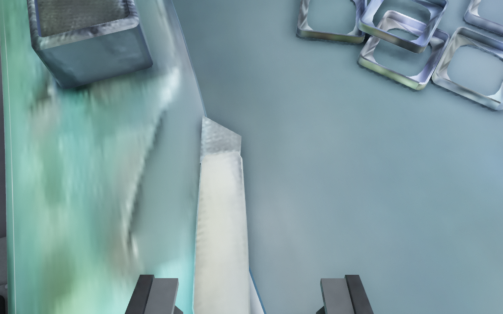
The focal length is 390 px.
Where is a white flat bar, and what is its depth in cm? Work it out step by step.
Position in the image: (220, 218)
Edge pixels: (197, 214), (246, 214)
Apparent size = 246 - 197 = 49 px
True size ~ 2.2 cm
Depth = focal length * true size / apparent size = 390 * 2.2 / 49 = 17.5 cm
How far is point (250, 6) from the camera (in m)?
0.25
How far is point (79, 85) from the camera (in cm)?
21.9
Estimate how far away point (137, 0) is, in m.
0.25
